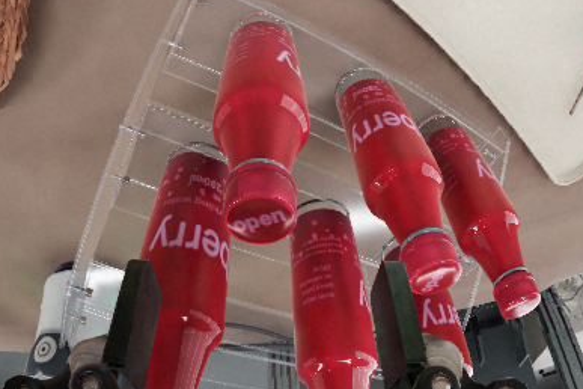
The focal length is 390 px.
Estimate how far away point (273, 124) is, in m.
0.167
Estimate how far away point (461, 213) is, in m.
0.247
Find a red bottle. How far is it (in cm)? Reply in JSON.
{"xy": [332, 252], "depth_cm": 24.8}
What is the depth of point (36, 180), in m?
0.378
